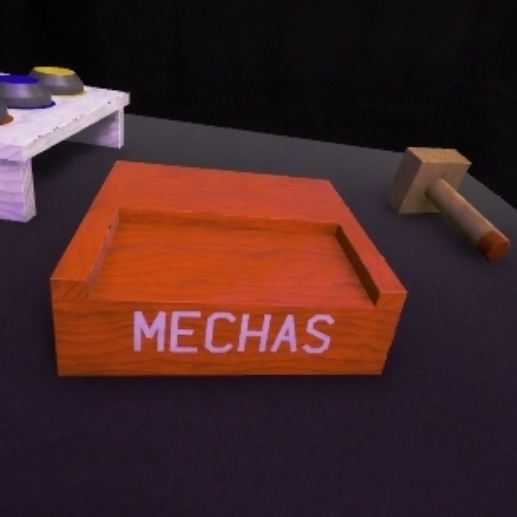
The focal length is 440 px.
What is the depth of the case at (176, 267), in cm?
17.4
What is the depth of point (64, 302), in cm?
15.4
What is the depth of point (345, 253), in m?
0.21
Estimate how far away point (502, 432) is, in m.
0.18
